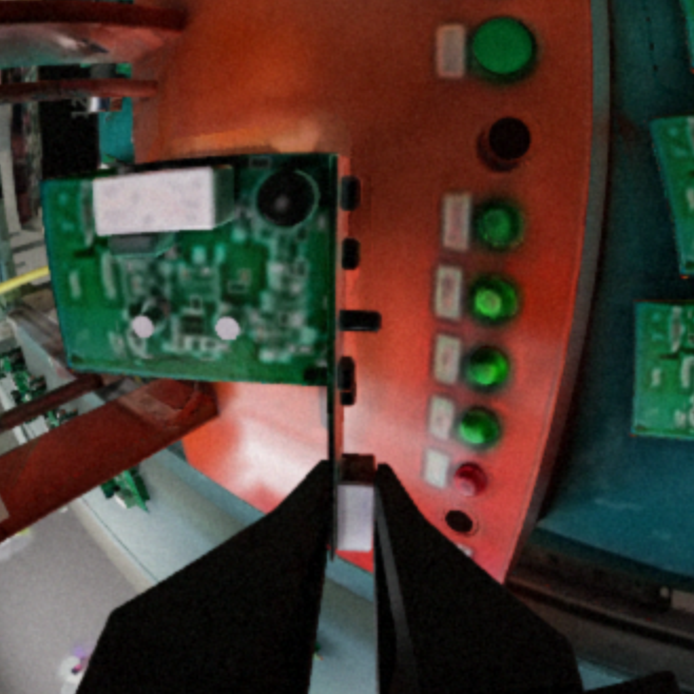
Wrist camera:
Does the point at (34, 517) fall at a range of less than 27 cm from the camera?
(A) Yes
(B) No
(A)
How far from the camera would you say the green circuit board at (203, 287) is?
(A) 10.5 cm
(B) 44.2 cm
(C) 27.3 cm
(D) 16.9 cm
(A)
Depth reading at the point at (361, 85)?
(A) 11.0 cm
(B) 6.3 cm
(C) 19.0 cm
(A)
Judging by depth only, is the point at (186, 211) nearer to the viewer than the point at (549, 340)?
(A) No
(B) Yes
(B)
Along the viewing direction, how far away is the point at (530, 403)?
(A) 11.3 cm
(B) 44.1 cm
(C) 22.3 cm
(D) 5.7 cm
(A)
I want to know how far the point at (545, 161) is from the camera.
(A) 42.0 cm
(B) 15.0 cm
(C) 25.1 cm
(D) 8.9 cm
(D)
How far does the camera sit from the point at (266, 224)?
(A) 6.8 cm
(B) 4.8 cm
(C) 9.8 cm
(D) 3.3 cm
(C)
